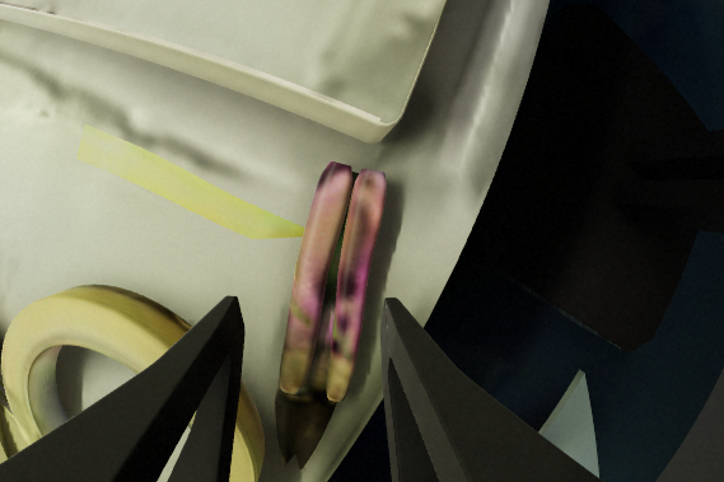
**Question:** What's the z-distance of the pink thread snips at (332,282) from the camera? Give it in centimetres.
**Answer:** The camera is 9.9 cm from the pink thread snips at (332,282).

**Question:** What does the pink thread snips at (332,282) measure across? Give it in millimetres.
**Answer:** Maybe 21 mm.

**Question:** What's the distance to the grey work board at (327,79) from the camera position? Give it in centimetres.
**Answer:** Its depth is about 7.3 cm.

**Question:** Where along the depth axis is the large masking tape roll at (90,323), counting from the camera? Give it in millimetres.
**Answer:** 87 mm from the camera.

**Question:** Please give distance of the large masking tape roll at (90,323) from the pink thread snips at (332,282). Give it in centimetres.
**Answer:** I get 7.4 cm.

